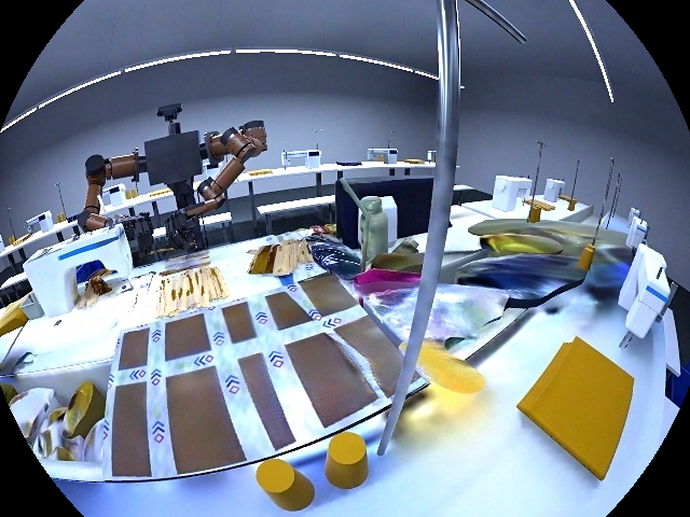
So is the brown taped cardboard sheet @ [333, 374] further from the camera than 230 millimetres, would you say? yes
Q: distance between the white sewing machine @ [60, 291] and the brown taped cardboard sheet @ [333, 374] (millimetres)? 984
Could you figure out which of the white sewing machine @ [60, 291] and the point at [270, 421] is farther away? white sewing machine @ [60, 291]
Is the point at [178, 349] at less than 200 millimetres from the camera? no
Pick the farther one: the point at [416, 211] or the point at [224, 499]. point at [416, 211]
